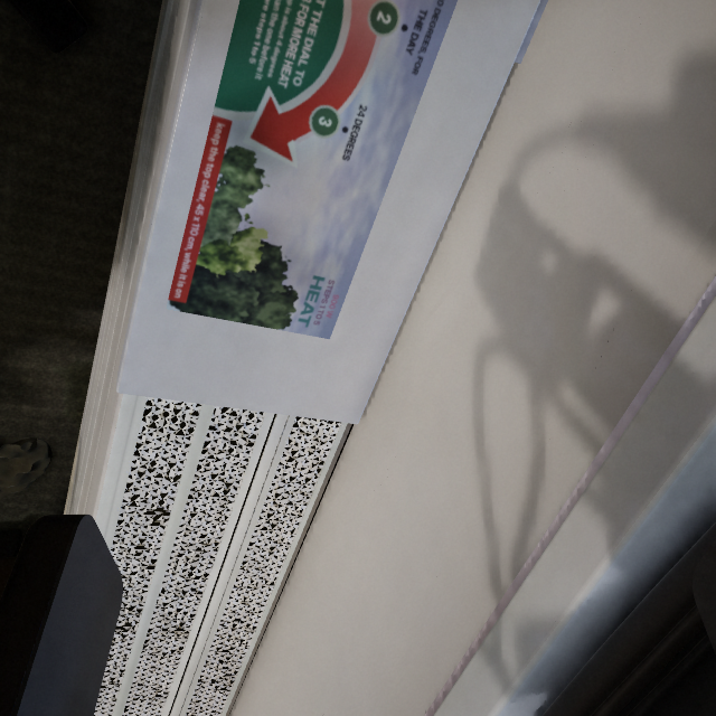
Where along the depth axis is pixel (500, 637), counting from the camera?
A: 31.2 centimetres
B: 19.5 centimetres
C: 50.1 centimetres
B: 19.5 centimetres
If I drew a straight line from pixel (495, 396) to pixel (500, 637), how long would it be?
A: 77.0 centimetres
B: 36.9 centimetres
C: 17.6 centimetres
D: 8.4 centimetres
D: 8.4 centimetres
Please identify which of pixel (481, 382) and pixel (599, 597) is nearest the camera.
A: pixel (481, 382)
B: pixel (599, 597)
B: pixel (599, 597)
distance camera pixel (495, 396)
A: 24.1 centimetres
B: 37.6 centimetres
A: 24.1 centimetres
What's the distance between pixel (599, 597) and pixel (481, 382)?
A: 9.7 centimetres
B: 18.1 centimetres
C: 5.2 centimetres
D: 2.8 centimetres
A: 9.7 centimetres
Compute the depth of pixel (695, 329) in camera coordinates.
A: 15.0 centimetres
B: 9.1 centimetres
A: 15.0 centimetres
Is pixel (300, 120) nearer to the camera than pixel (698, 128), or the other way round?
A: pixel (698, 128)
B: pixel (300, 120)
A: pixel (698, 128)
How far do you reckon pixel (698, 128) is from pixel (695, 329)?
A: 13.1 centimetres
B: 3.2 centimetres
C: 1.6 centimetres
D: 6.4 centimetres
D: 6.4 centimetres
